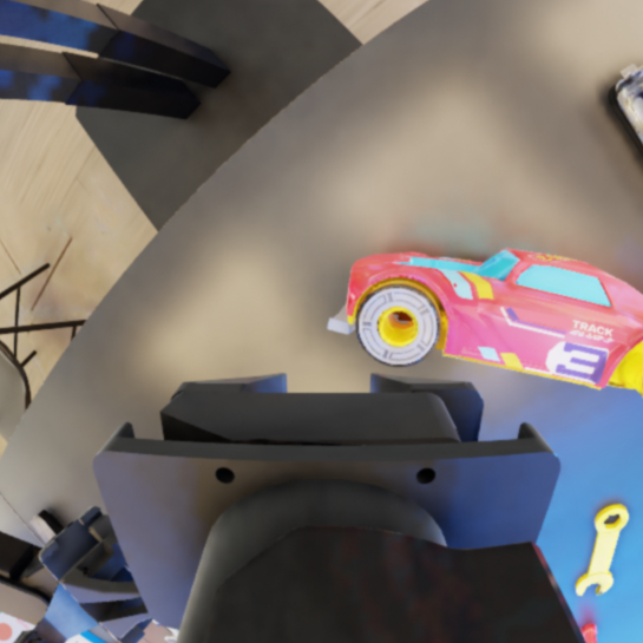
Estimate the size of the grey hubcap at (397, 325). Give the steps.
Physical size ≈ 3.9 cm
Endpoints: (397, 286), (397, 364)
Apparent size = 364 − 286 = 78 px
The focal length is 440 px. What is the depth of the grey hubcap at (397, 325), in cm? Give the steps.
Depth = focal length × physical size / apparent size = 440 × 3.9 / 78 = 22.0 cm
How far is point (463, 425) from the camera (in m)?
0.111
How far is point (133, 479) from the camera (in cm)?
8.3
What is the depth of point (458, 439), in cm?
8.7
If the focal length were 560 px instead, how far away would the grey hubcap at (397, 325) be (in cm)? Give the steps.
Depth = focal length × physical size / apparent size = 560 × 3.9 / 78 = 28.0 cm
